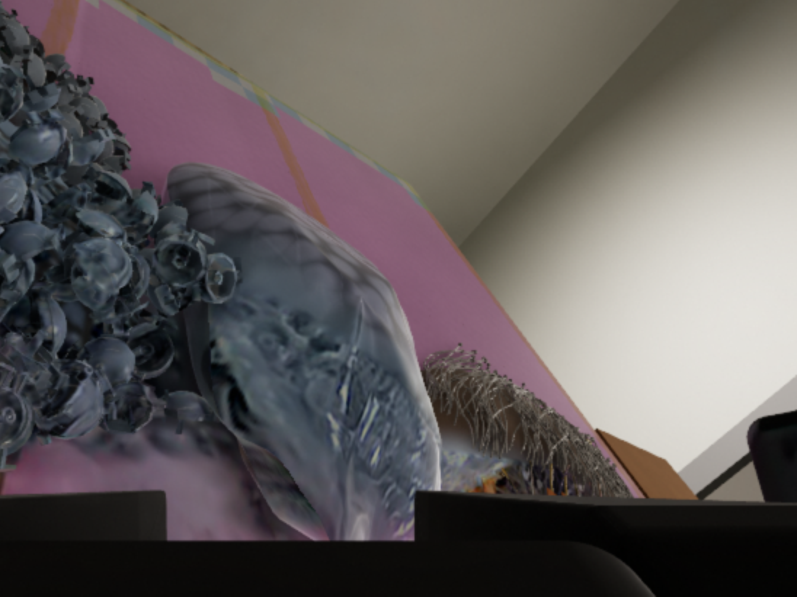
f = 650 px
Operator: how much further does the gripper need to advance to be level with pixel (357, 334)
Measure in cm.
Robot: Still 18.9 cm.
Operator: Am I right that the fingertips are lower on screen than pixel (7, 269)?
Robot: Yes.
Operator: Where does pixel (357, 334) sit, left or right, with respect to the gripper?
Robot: Pretty sure it's right.
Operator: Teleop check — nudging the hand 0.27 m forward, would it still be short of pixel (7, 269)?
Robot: no
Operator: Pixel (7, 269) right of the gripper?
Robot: no
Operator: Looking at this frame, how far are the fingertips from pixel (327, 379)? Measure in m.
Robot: The gap is 0.168 m.
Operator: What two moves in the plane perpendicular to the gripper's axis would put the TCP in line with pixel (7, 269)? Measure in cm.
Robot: Go 10.7 cm left and 3.8 cm up.
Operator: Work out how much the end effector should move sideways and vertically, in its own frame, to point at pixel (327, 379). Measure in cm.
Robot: Move 0.6 cm right and 1.3 cm down.
